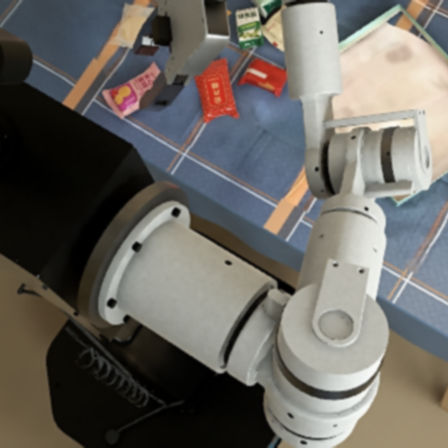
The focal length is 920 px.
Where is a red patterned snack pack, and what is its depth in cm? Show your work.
Pixel: (215, 87)
Opposite edges: (199, 95), (231, 87)
Size in pixels = sqrt((231 - 199)**2 + (95 - 87)**2) = 33 px
Actual size ~ 5.7 cm
Distance = focal length * actual size / size in pixels = 920 * 5.7 / 33 = 158.9 cm
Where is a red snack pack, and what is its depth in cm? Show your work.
Pixel: (256, 70)
Opposite edges: (245, 71), (283, 85)
Size in pixels = sqrt((283 - 245)**2 + (85 - 71)**2) = 40 px
Actual size ~ 7.3 cm
Distance = focal length * actual size / size in pixels = 920 * 7.3 / 40 = 167.9 cm
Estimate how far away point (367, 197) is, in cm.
117.5
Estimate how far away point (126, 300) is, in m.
0.96
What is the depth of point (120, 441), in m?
1.92
